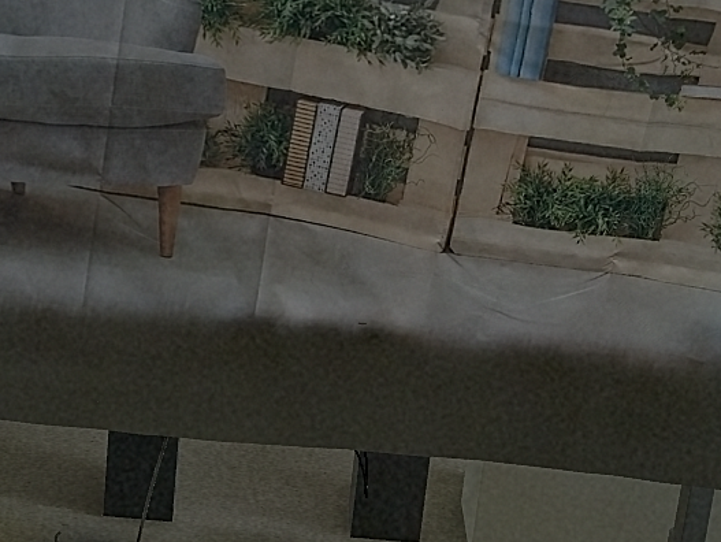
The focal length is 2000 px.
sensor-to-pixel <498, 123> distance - 269 cm
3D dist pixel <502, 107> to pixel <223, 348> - 52 cm
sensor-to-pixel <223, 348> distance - 281 cm
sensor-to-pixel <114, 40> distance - 268 cm
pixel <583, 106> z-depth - 267 cm
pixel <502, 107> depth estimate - 267 cm
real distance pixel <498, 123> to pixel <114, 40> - 53 cm
